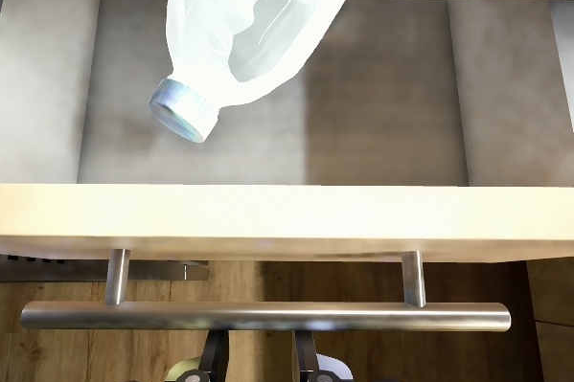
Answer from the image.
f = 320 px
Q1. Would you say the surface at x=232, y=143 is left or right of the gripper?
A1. left

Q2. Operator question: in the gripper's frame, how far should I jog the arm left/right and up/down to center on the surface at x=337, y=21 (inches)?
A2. 2.0 to the right / 6.7 up

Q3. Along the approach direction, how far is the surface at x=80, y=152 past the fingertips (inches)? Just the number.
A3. 2.5

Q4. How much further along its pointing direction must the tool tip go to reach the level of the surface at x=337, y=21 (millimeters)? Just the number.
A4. 102

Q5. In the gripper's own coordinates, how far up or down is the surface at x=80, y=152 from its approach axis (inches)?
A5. 3.3 up

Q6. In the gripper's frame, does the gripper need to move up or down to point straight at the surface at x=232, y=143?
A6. up

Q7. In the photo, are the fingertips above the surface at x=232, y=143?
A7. no

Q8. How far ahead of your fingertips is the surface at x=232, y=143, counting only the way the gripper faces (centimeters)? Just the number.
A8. 6.6

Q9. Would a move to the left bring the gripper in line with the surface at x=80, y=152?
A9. yes

